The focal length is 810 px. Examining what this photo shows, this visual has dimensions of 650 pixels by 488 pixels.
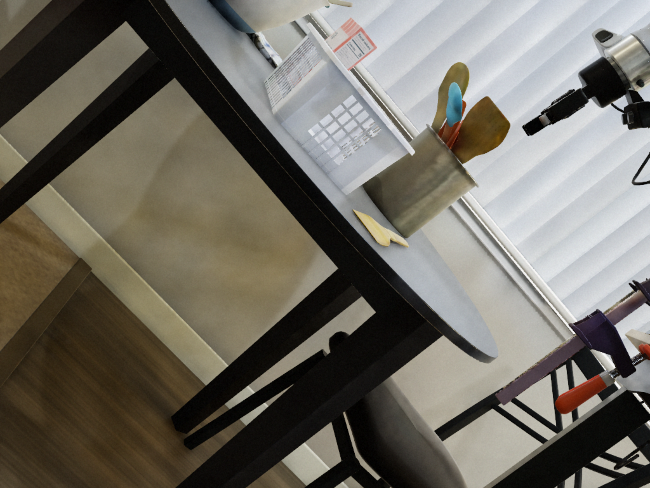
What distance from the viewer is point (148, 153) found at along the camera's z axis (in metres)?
2.081

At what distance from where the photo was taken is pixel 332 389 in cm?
120.7

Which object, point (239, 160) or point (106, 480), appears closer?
point (106, 480)

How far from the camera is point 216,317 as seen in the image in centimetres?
221.9

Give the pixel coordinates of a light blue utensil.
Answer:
[454, 91]

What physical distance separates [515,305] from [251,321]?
0.728m

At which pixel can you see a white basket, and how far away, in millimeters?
(327,100), 1092 millimeters

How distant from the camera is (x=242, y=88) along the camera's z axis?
1.033 meters

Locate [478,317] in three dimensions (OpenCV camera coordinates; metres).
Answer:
(0.303, 0.144, 1.598)

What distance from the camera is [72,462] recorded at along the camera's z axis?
1.551 meters

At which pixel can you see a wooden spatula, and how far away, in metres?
[477, 122], 1.324 metres

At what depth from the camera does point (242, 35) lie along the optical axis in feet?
5.054

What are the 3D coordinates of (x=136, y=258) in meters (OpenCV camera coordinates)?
(-0.502, 0.040, 2.164)

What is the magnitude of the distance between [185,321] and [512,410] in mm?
964

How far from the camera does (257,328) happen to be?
2.231m

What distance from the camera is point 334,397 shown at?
1.207 m

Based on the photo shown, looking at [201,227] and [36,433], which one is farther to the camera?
[201,227]

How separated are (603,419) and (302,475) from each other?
1.253 metres

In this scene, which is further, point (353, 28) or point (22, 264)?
point (22, 264)

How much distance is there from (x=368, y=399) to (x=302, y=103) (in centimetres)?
75.4
